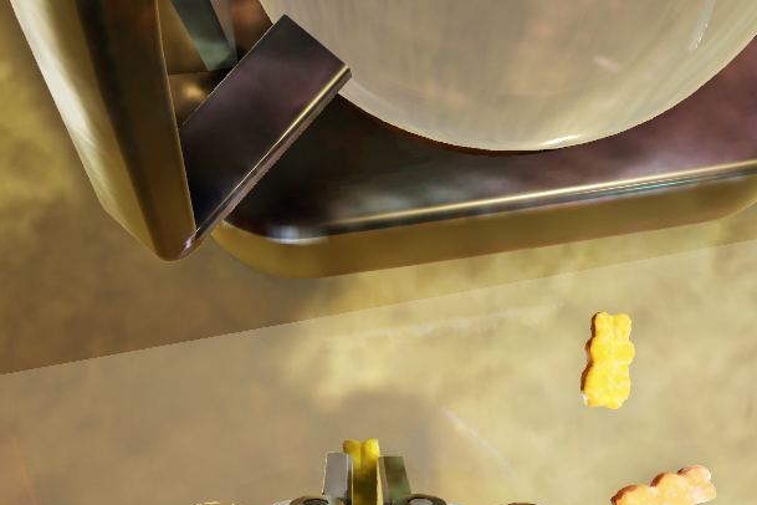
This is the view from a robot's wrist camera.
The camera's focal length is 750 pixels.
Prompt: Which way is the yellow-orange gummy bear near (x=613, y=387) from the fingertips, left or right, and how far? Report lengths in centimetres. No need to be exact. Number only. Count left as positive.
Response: -7

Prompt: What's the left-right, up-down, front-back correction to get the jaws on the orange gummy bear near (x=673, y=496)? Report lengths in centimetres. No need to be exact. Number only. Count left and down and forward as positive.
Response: [-9, +1, +2]

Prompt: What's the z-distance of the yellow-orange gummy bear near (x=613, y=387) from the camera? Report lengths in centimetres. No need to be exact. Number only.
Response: 22

